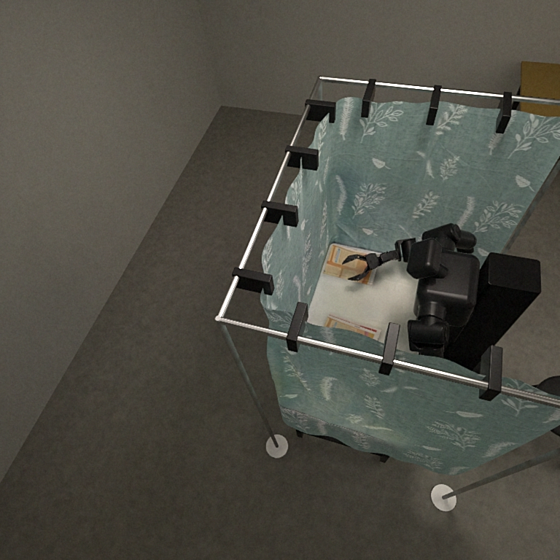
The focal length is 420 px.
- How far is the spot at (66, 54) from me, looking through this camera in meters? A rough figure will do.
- about 2.4 m
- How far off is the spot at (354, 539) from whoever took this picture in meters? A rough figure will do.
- about 2.3 m
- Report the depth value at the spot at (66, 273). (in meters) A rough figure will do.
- about 2.7 m
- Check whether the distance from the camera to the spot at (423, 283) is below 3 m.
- yes
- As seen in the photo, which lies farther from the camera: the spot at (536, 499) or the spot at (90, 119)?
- the spot at (90, 119)
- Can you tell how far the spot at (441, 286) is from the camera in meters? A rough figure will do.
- about 1.6 m
